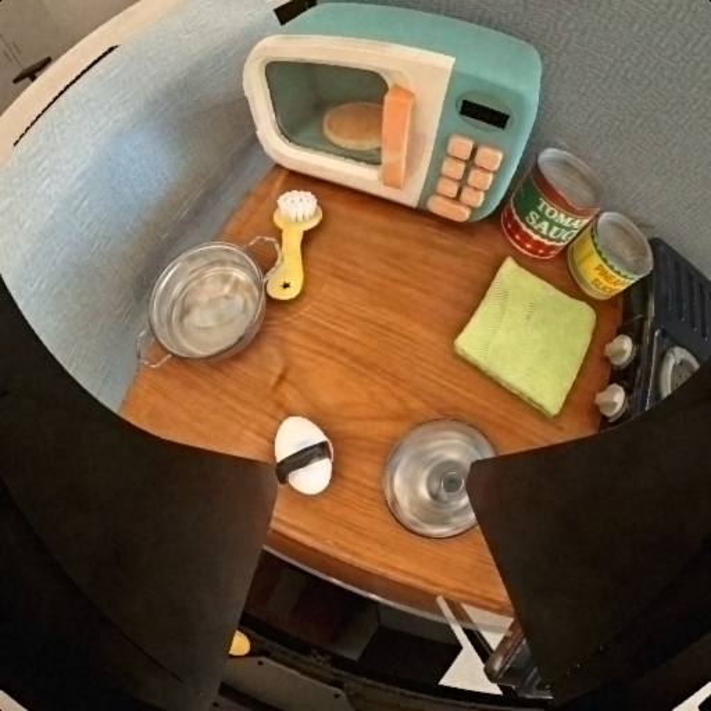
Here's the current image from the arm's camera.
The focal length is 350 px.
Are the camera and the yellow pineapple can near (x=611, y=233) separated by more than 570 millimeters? nope
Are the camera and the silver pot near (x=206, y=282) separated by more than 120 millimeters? yep
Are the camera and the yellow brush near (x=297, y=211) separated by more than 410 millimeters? nope
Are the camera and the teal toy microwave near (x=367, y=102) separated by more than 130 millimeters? yep
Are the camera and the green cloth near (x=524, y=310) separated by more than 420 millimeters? nope
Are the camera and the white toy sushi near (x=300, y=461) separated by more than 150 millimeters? yep
